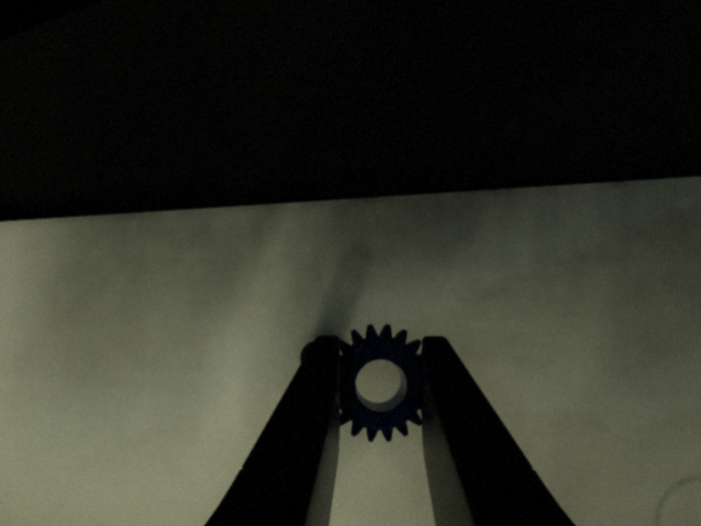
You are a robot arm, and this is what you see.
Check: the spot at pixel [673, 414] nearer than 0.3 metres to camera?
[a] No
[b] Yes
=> [b]
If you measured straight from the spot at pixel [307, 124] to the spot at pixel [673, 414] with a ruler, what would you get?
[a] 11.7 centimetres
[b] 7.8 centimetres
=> [a]
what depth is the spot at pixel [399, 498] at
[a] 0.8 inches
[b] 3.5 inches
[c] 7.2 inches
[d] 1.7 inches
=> [c]
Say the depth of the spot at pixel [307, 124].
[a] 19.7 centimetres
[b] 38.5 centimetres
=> [a]
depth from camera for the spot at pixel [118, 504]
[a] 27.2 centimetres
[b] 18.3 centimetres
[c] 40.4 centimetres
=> [b]
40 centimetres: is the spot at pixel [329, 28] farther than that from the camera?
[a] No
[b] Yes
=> [a]
